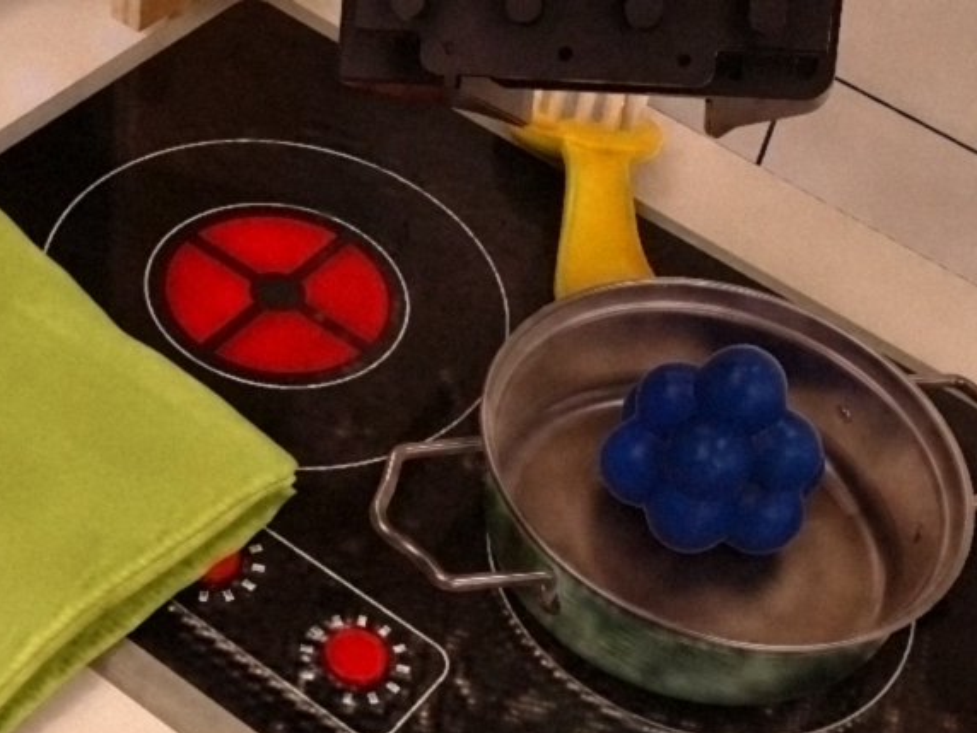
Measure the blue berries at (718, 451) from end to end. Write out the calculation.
True span ~ 4.4 cm
Endpoints: (644, 376), (798, 531)
Apparent span = sqrt((798 - 644)**2 + (531 - 376)**2) = 218 px
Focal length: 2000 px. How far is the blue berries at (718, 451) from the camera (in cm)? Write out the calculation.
Distance = focal length * true span / apparent span = 2000 * 4.4 / 218 = 40.4 cm
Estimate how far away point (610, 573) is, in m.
0.41
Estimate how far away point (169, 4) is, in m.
0.52
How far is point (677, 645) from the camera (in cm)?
37.3
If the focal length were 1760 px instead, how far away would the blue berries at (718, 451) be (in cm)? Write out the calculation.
Distance = focal length * true span / apparent span = 1760 * 4.4 / 218 = 35.5 cm
